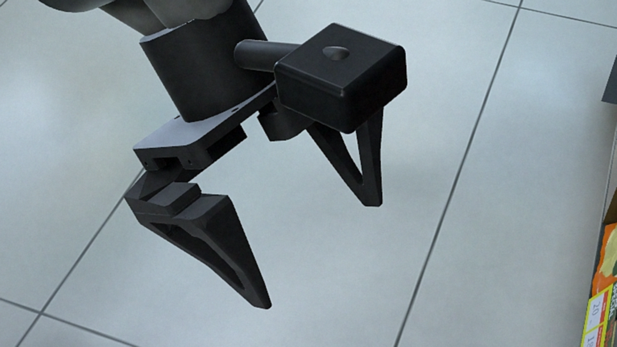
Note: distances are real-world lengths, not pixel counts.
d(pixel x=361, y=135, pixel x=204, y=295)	1.1 m
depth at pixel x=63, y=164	1.8 m
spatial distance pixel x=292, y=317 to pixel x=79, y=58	0.9 m
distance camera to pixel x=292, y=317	1.5 m
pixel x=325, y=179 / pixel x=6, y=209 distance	0.6 m
